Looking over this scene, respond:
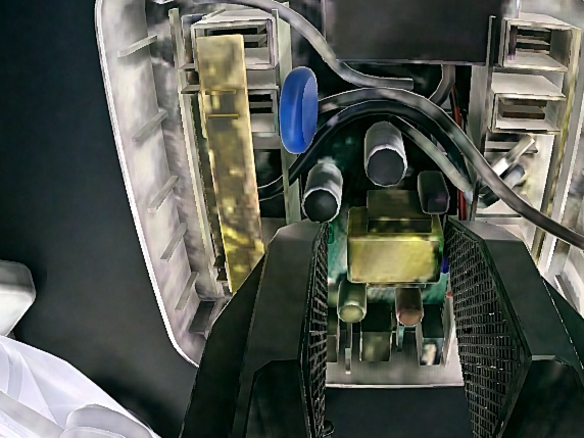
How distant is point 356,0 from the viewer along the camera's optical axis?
0.07 meters

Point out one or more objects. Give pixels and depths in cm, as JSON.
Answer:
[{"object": "brass strip", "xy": [223, 145], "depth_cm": 8.1}]

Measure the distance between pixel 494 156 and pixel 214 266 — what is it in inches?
2.70

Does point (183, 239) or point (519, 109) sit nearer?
point (519, 109)

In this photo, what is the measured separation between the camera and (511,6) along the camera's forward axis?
0.07m

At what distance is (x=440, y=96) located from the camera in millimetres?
80

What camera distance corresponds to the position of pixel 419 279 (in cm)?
9.5

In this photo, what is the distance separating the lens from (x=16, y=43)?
105mm

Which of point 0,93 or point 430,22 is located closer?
point 430,22

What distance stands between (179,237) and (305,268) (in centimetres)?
4.9

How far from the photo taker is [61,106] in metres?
0.11

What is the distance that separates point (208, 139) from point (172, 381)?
0.12 m

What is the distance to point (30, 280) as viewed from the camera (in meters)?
0.14

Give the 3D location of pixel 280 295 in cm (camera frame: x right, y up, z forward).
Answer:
(-0.2, -1.0, 6.4)

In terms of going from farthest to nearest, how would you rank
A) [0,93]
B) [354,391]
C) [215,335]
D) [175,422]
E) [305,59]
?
[175,422], [354,391], [0,93], [305,59], [215,335]

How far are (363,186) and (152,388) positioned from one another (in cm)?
12.2

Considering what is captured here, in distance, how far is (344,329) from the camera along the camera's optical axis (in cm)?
12.4

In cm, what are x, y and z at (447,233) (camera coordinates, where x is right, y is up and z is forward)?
(3.3, -0.3, 9.6)
